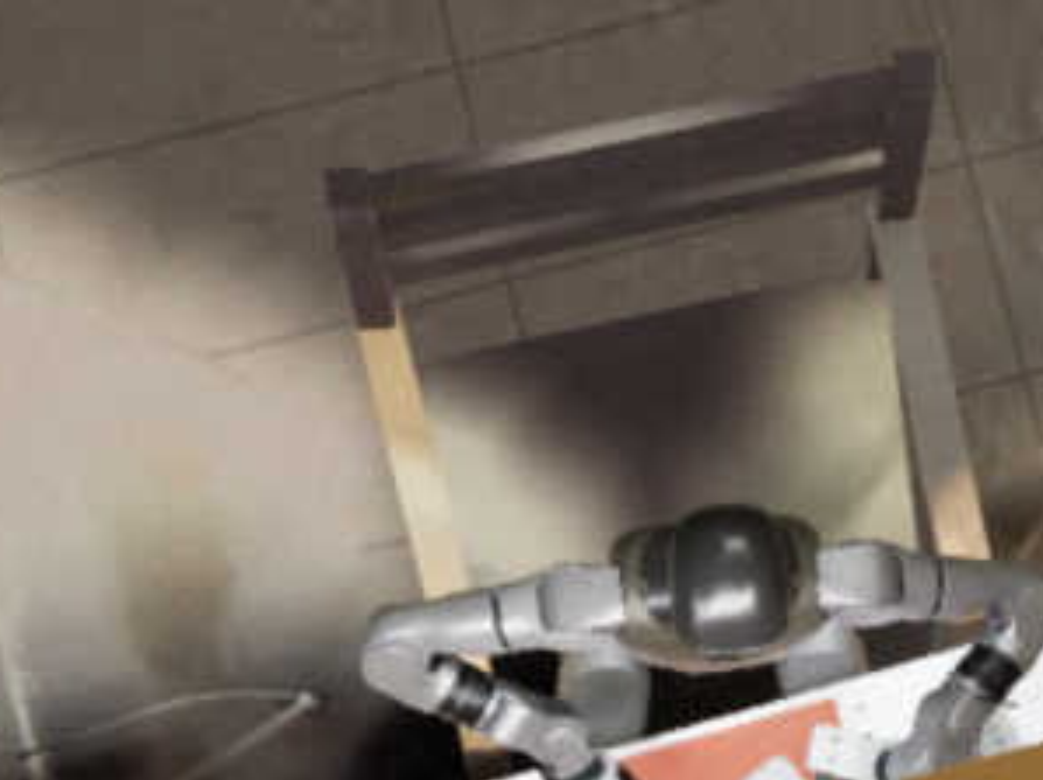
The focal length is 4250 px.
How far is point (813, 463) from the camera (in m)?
4.849
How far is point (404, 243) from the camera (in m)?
4.366
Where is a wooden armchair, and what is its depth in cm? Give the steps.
Location: (491, 452)
Endpoints: (367, 367), (937, 305)
Apparent size = sqrt((937 - 367)^2 + (367 - 305)^2) = 573 px
Actual size: about 62.1 cm
Distance = focal length * actual size / apparent size = 4250 * 62.1 / 573 = 460.6 cm
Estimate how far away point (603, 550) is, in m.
4.805
